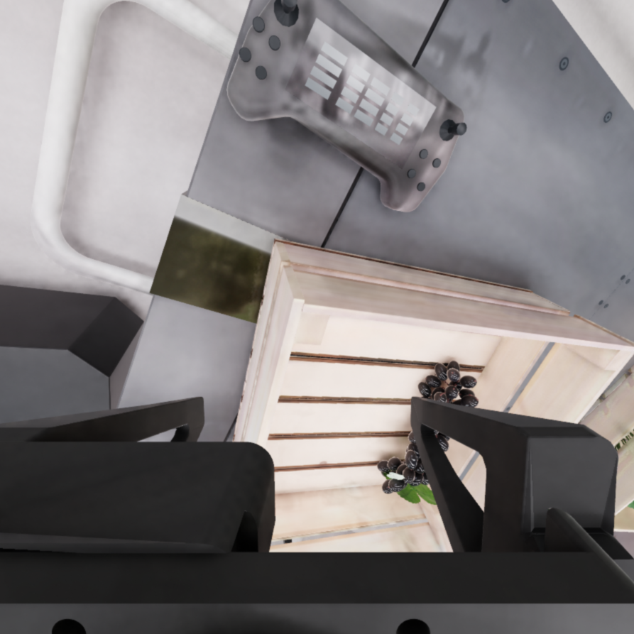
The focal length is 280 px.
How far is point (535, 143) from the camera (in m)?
0.325
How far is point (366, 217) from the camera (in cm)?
31.3
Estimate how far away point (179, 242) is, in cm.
27.7
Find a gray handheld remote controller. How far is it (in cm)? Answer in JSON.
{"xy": [410, 140], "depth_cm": 25.7}
